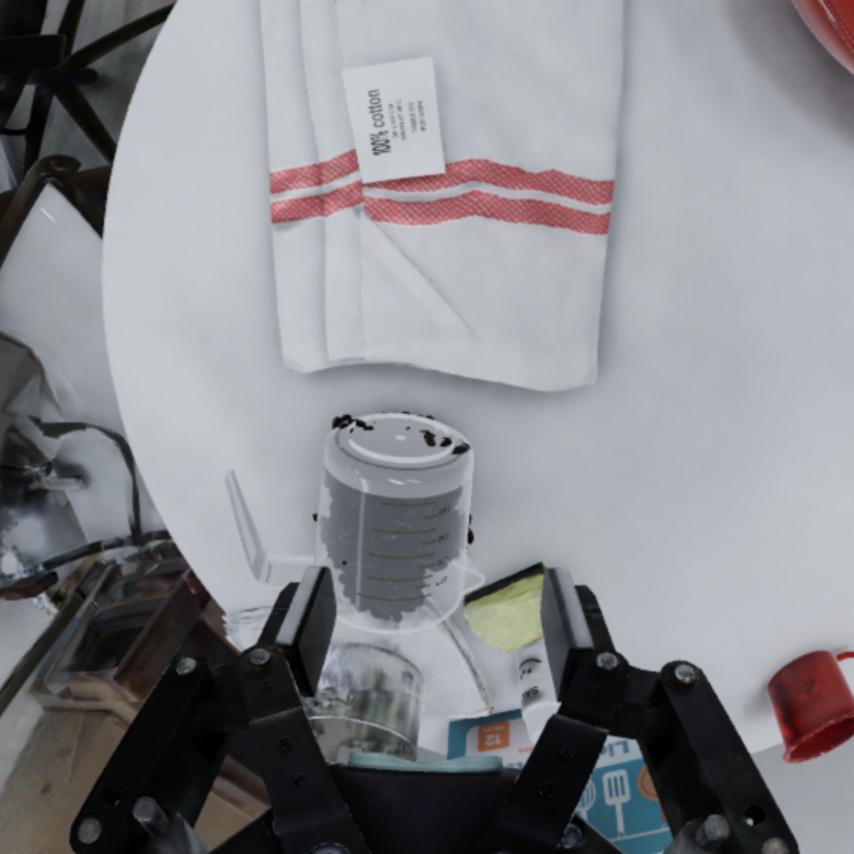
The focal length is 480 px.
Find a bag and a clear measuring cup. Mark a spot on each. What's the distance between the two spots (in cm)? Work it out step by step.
Bag: pixel (3, 362), depth: about 36.0 cm
Clear measuring cup: pixel (403, 524), depth: about 19.8 cm
Offset across the image: about 50.4 cm
Depth offset = 36.0 - 19.8 = 16.2 cm
Straight-line distance = sqrt(offset across the image^2 + depth offset^2) = sqrt(50.4^2 + 16.2^2) = 52.9 cm
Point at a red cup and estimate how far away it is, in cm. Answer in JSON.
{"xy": [803, 696], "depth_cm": 32.5}
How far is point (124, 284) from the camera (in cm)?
20.7
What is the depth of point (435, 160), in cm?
16.2
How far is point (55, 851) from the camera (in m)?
0.30
